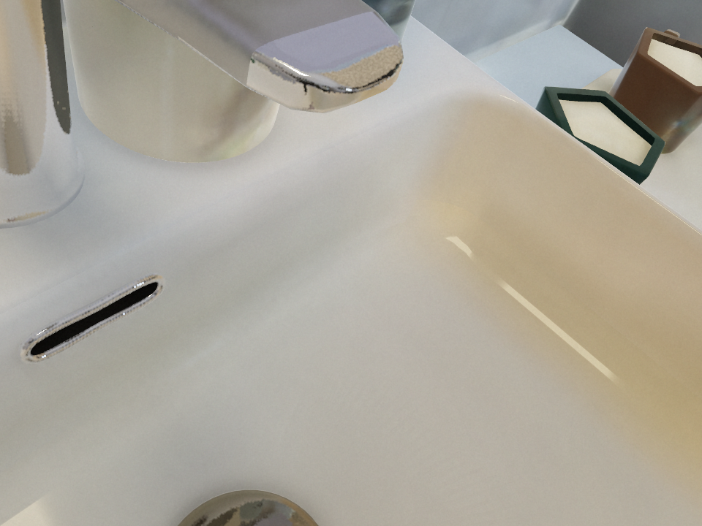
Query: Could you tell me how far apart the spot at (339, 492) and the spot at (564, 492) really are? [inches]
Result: 4.3
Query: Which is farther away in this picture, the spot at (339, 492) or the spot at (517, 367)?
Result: spot at (517, 367)
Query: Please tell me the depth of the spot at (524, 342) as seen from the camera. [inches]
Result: 14.1
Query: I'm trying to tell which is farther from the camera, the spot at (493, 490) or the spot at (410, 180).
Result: spot at (410, 180)
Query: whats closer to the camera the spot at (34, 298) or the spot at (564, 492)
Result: spot at (34, 298)
